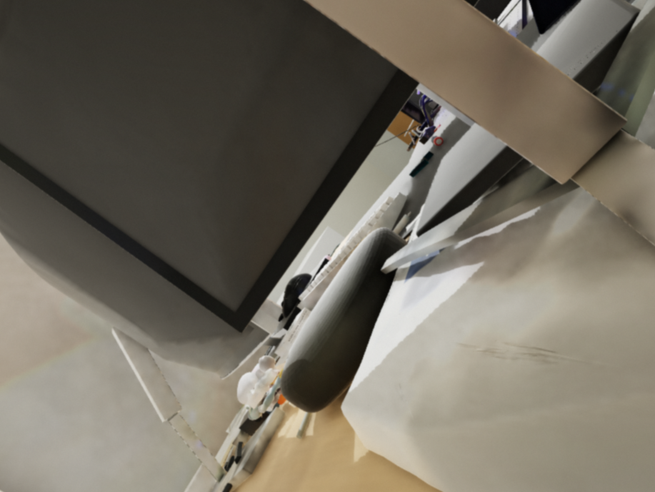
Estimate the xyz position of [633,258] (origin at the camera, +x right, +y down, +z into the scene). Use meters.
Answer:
(0.097, 0.004, 0.134)

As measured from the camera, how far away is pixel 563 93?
0.133m

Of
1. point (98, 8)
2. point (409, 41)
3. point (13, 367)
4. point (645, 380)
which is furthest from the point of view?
point (13, 367)

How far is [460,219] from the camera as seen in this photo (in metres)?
0.244

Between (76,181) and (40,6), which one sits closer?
(40,6)

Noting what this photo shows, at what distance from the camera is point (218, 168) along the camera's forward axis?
26.2cm

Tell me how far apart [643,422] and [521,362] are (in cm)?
4.6

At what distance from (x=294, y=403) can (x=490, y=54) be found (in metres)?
0.339

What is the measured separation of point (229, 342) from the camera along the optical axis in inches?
17.44

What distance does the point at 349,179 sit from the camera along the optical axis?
26.9 cm

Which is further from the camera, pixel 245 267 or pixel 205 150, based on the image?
pixel 245 267

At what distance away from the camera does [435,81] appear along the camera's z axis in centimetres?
13.9

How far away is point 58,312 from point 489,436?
111.7 cm

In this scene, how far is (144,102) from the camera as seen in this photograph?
25.5cm

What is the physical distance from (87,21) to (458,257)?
26.9cm

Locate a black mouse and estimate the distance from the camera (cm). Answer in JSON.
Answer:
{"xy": [288, 299], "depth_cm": 101.2}

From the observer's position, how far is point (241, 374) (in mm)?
1108

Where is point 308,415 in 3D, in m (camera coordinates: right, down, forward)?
(-0.020, 0.181, 0.440)
